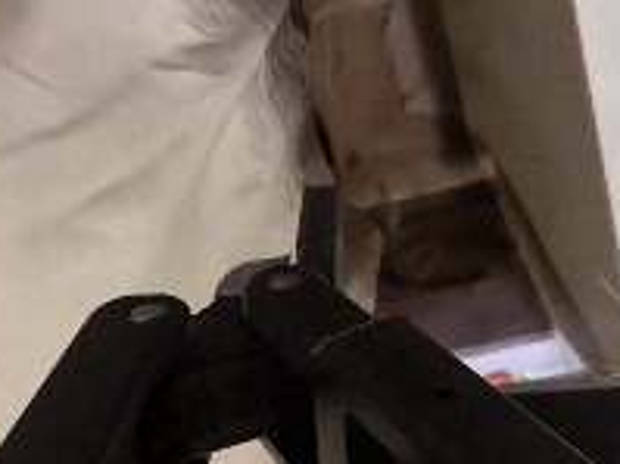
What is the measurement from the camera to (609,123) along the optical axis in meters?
0.42

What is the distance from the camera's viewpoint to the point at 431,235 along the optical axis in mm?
1081

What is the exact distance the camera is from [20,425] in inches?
3.76

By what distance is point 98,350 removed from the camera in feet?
0.35

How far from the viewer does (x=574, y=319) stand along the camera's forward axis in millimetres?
612

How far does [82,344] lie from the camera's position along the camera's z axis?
109 mm

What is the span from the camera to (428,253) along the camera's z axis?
1031mm
